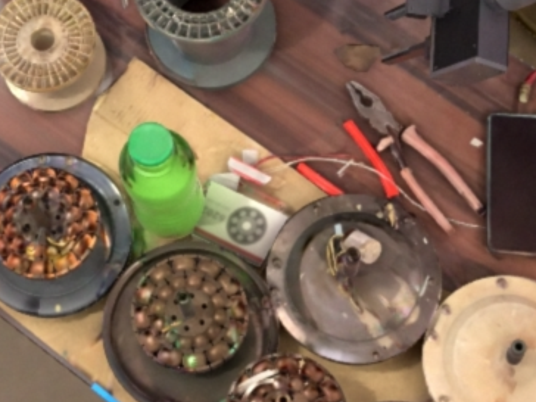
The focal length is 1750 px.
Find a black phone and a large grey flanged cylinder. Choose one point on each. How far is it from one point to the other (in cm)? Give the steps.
Black phone: at (517, 231), depth: about 196.0 cm
Large grey flanged cylinder: at (183, 49), depth: about 206.4 cm
Offset across the image: about 42.0 cm
Depth offset = 206.4 - 196.0 = 10.4 cm
Straight-line distance = sqrt(offset across the image^2 + depth offset^2) = sqrt(42.0^2 + 10.4^2) = 43.3 cm
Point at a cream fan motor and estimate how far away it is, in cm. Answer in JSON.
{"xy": [527, 333], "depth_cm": 186.7}
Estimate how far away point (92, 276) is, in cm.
197.2
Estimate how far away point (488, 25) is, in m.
1.836
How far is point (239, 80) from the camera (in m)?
2.070
